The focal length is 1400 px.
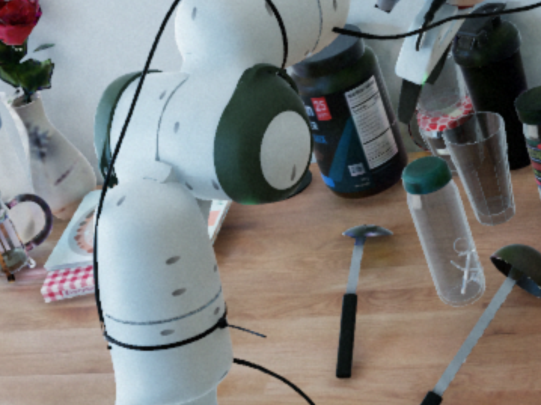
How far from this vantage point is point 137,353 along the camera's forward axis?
1230mm

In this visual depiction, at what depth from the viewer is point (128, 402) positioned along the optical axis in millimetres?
1275

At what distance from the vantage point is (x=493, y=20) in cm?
191.4

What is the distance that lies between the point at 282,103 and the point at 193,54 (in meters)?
0.11

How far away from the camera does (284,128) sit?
46.97 inches

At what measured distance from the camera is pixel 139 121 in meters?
1.25

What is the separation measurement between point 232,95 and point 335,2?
0.17 metres

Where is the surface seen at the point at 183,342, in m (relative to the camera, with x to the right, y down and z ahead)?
(-0.076, 0.122, 1.223)

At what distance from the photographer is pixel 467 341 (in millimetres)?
1624

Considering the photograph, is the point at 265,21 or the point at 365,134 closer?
the point at 265,21

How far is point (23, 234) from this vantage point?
2.29m

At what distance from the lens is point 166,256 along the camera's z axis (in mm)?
1197

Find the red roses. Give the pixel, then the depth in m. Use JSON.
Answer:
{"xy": [11, 50], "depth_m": 2.194}

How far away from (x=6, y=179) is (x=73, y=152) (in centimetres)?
11.8

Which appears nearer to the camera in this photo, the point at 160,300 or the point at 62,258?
the point at 160,300

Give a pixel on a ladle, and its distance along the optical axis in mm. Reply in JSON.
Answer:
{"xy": [528, 264], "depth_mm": 1667}

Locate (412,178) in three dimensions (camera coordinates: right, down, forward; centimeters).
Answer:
(16.9, -2.9, 167.9)

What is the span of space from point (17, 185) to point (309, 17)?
1087 mm

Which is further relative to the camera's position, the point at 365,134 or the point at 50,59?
the point at 50,59
